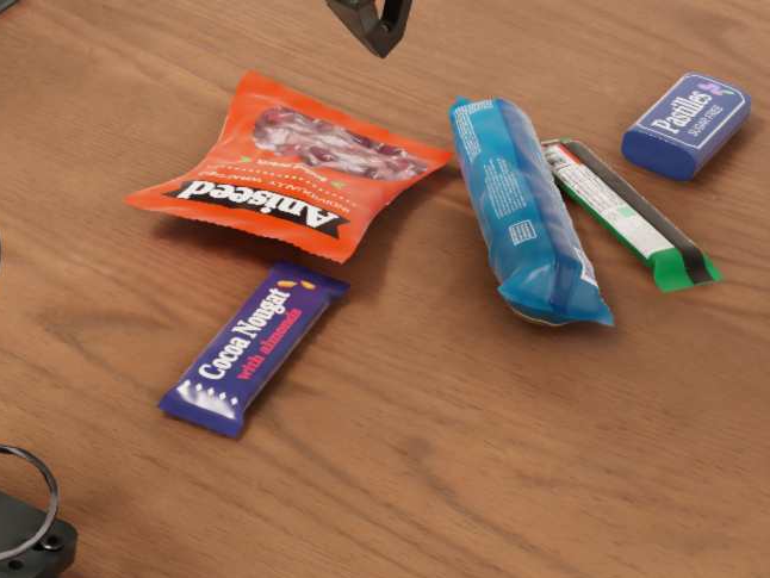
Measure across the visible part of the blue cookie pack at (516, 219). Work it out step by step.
Physical span ≈ 4.2 cm
Edges: (483, 233), (562, 200)
Apparent span = sqrt((562 - 483)^2 + (233 - 200)^2) = 86 px
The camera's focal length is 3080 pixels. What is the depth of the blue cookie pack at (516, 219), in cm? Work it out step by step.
Distance = focal length * physical span / apparent span = 3080 * 4.2 / 86 = 150.4 cm
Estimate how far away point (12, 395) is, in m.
1.351
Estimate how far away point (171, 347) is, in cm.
139.7
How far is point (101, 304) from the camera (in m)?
1.417
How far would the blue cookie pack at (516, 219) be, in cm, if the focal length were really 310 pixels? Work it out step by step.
Distance = focal length * physical span / apparent span = 310 * 4.2 / 86 = 15.1 cm
